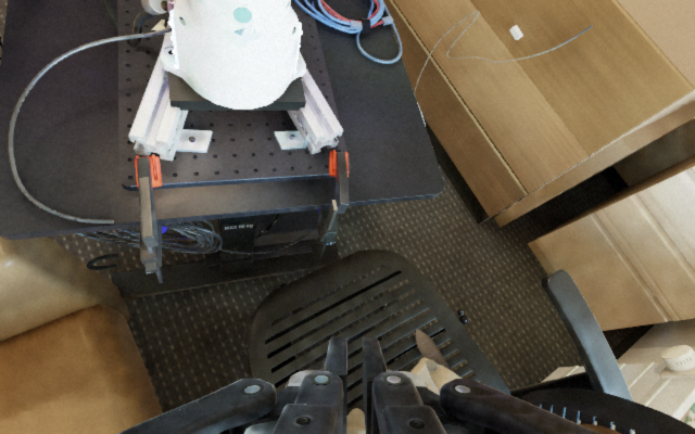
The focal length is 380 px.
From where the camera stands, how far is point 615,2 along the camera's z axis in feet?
2.73

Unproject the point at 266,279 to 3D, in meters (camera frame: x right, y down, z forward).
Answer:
(-0.247, 0.191, 1.152)

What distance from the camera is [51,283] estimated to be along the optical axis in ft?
1.82

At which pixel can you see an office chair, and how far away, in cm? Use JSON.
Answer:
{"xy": [598, 382], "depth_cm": 57.7}

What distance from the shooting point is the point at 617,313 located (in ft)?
4.12

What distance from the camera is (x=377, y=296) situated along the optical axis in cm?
122.6

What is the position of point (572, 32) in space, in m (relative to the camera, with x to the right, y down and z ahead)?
(0.551, -0.452, 0.922)

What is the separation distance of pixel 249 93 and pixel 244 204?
143mm

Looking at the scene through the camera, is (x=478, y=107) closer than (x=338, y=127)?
No

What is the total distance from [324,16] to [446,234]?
93.2 cm

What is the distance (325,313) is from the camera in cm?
75.3

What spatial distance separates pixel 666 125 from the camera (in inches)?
42.33

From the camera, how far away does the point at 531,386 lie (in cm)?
72.5

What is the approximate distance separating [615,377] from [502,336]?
2.408 feet

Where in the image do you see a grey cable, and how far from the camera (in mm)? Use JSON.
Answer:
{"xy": [12, 123], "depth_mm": 422}

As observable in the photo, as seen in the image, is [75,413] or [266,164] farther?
[75,413]

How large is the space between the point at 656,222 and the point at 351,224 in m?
0.89

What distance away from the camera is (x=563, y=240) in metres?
1.33

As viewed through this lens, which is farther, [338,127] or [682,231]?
[682,231]
